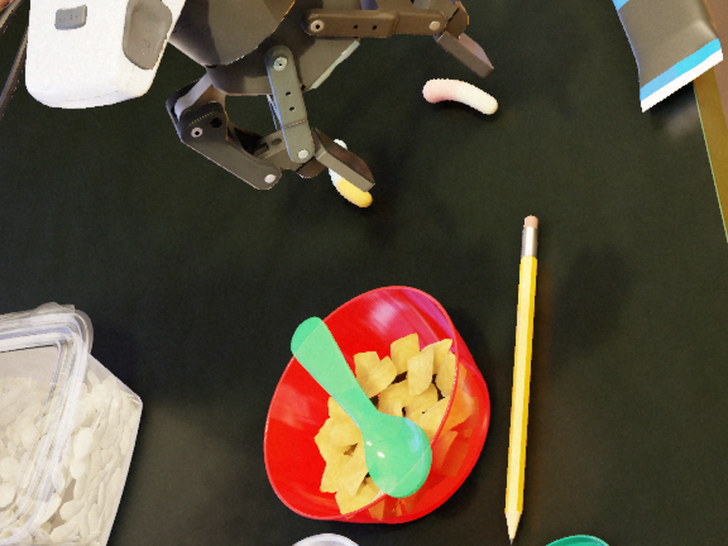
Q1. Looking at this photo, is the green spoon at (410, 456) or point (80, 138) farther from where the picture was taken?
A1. Point (80, 138).

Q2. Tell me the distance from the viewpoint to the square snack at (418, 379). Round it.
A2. 5 feet.

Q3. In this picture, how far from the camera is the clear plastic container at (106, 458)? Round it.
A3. 5 feet.

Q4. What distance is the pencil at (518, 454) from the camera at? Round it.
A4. 5 feet.

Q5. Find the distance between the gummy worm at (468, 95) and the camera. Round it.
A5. 5 feet.

